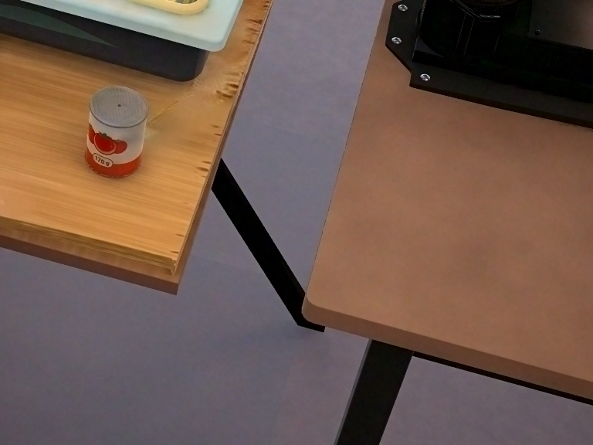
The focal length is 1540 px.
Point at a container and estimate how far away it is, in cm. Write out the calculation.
Position in the image: (105, 137)
Edge pixels: (112, 178), (121, 86)
Span in pixels = √((121 - 112)² + (178 - 86)²) = 92 px
Real span ≈ 7.3 cm
Distance from the camera = focal length × real span / span in pixels = 1540 × 7.3 / 92 = 122.2 cm
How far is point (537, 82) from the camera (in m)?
1.394
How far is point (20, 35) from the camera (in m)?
1.299
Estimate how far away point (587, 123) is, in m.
1.388
